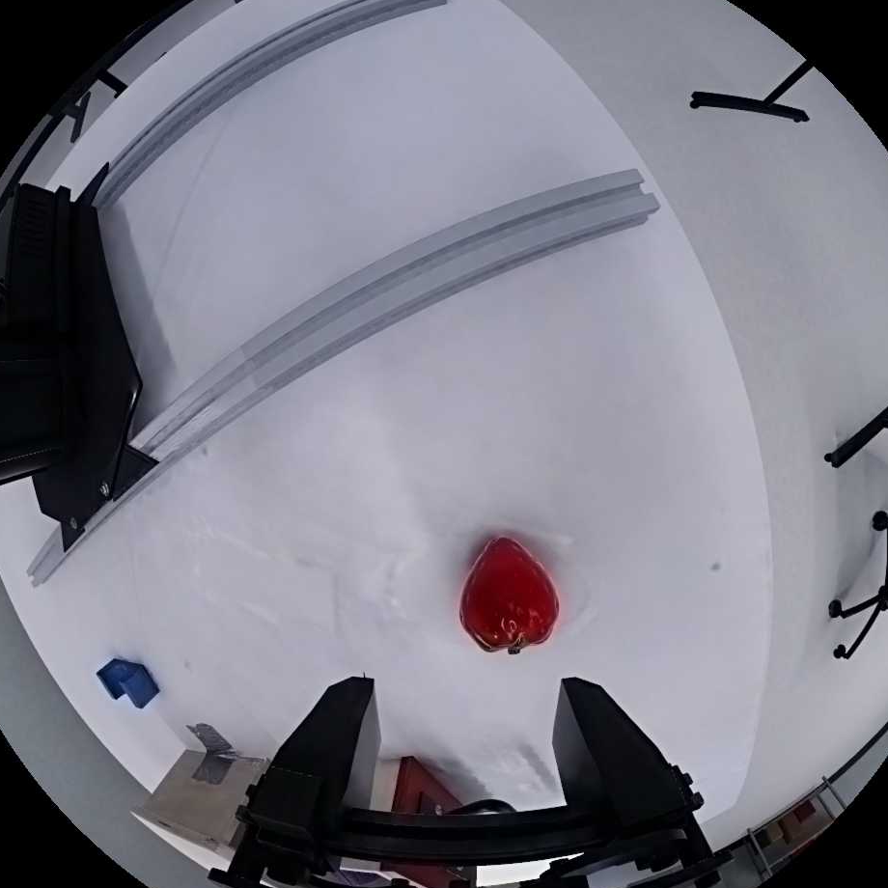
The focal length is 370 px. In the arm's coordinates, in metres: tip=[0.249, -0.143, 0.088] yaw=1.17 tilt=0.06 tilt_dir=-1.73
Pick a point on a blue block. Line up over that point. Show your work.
Blue block: pixel (116, 679)
Going straight down, the gripper lands at: (470, 632)
Gap right in the image ~ -0.311 m
Gap up in the image ~ -0.144 m
Image right, in the arm's axes = (cos(yaw), sin(yaw)) = (cos(1.17), sin(1.17)) = (0.390, 0.921)
Image up, in the arm's axes = (-sin(yaw), cos(yaw)) = (-0.921, 0.390)
Move = gap right * image right + gap up * image up = -0.311 * (0.390, 0.921) + (-0.144) * (-0.921, 0.390) = (0.011, -0.343) m
New position = tip + move = (0.249, -0.143) + (0.011, -0.343) = (0.260, -0.486) m
Distance to move = sqrt(0.011**2 + (-0.343)**2) = 0.343 m
Lined up to begin with (within 0.02 m)? 0.343 >= 0.02, so no
